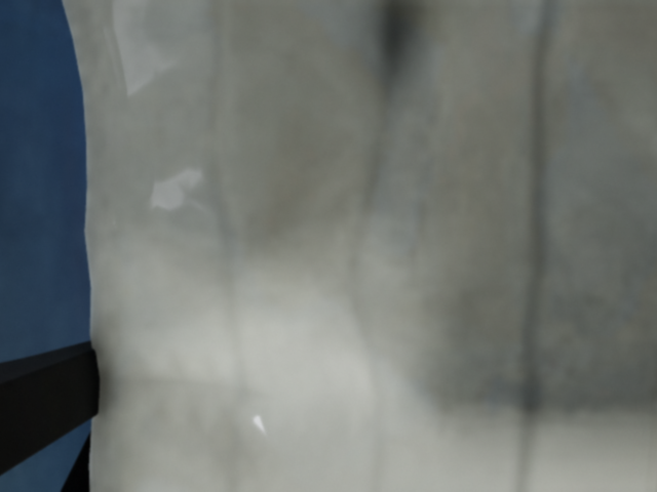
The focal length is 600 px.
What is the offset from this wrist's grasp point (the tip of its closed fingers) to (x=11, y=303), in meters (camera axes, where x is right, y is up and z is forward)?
(-0.075, 0.008, 0.014)

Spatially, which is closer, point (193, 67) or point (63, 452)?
point (193, 67)

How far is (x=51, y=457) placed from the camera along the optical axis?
0.144 metres

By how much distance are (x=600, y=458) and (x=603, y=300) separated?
0.075ft

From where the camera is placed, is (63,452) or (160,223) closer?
(160,223)

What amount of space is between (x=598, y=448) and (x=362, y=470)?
3.3cm

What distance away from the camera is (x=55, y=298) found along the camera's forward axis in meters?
0.146

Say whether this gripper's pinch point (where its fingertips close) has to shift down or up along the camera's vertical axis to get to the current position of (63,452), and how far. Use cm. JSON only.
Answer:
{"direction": "down", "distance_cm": 3.1}

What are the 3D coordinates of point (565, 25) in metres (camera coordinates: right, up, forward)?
(0.029, 0.027, 0.075)

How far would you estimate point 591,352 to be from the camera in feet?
0.269

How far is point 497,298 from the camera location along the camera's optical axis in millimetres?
82

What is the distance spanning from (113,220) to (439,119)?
0.044 metres

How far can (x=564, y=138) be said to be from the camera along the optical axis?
0.078 m

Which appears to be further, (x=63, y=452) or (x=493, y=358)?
(x=63, y=452)

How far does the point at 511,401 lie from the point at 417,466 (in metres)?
0.016

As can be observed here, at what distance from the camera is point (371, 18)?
74mm

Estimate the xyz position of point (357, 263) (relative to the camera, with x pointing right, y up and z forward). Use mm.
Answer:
(4, -2, 80)

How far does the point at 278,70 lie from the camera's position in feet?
0.248

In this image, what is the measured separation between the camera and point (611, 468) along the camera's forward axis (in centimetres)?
8.5

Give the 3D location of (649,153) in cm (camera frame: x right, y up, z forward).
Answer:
(4.1, 1.2, 7.8)

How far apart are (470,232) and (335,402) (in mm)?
30

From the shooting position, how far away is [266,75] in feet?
0.248

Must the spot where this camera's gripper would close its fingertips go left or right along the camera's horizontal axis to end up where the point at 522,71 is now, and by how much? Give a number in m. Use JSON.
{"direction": "right", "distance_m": 0.017}

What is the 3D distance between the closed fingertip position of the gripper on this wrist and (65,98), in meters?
0.101

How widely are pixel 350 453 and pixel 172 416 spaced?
1.03 inches
